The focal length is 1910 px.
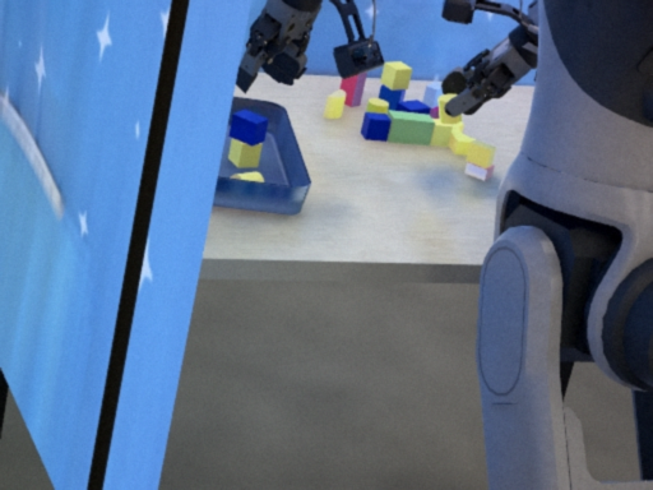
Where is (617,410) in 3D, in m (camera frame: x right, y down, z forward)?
(0.548, 0.310, 3.586)

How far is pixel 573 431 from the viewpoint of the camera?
78.09 inches

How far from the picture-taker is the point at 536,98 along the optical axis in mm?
2023

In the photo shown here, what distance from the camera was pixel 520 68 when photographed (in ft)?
7.769

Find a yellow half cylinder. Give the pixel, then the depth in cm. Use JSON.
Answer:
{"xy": [336, 102], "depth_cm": 255.4}

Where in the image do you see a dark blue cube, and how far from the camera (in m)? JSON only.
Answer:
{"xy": [244, 130], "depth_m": 2.324}

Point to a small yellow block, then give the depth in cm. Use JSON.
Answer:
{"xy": [444, 129], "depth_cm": 254.1}

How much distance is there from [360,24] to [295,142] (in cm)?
18.6

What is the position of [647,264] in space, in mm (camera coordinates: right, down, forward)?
(326, 20, 1939)

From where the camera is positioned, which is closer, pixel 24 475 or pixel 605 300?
pixel 605 300

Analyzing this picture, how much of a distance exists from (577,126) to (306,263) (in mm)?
362

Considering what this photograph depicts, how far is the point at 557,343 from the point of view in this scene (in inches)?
78.30

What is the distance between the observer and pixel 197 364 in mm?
3421

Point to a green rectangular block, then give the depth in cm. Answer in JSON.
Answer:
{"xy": [403, 124], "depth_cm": 251.8}

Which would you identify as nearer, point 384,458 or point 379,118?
point 379,118

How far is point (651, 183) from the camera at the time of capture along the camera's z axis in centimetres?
195.2

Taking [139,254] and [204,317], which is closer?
[139,254]

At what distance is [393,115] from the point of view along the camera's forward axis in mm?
2519

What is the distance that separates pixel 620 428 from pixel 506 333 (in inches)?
61.23

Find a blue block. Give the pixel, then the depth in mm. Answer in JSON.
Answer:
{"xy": [371, 121], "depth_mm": 2507}

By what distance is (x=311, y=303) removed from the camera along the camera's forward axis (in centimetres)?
373.7

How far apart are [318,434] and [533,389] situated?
1325 millimetres
